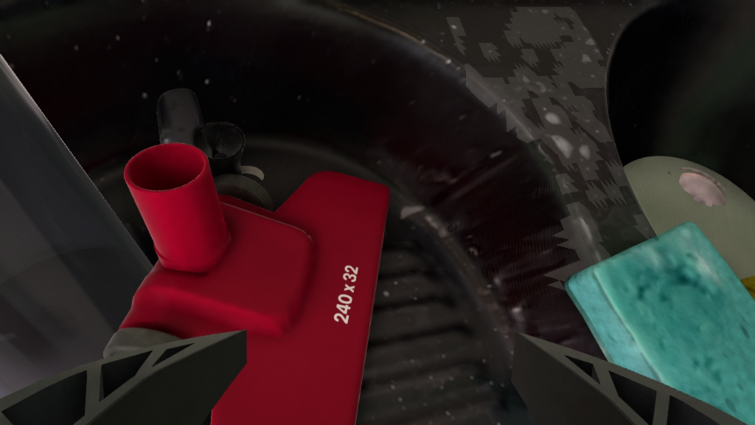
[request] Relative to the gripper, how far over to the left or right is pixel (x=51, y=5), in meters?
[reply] left 0.226 meters
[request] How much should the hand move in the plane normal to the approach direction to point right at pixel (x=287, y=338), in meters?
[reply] left 0.056 meters, then down 0.053 meters
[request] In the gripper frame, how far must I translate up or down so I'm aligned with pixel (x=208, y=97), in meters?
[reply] up 0.106 meters
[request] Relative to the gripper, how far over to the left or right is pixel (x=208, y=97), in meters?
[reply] left 0.156 meters
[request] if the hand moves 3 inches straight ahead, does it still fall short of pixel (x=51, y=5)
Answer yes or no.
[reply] yes
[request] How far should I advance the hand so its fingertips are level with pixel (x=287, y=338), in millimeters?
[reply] 115 millimeters
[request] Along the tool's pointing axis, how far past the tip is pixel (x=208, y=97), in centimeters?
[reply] 25.4 centimeters
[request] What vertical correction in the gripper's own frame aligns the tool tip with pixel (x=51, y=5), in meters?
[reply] up 0.157 meters
